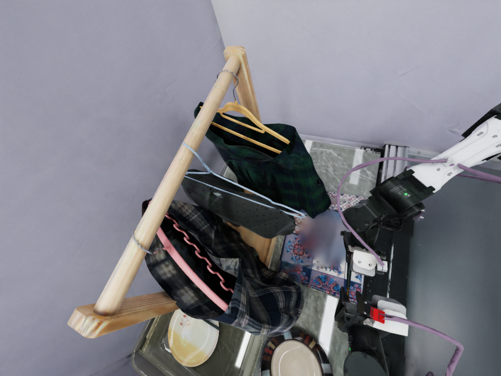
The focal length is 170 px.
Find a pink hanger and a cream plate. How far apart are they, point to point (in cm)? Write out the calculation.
Pink hanger: pixel (216, 300), depth: about 28.5 cm
Cream plate: pixel (201, 339), depth: about 65.2 cm
Difference in the image plane: about 40.2 cm
Depth difference = 65.2 - 28.5 = 36.7 cm
Straight-line distance = sqrt(difference in the image plane^2 + depth difference^2) = sqrt(40.2^2 + 36.7^2) = 54.4 cm
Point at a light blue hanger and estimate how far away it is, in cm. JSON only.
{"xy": [303, 217], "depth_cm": 38.3}
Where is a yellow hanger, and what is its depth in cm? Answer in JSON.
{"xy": [244, 110], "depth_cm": 43.4}
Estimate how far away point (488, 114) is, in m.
0.347
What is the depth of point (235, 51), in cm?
37.4
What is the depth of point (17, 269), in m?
0.340
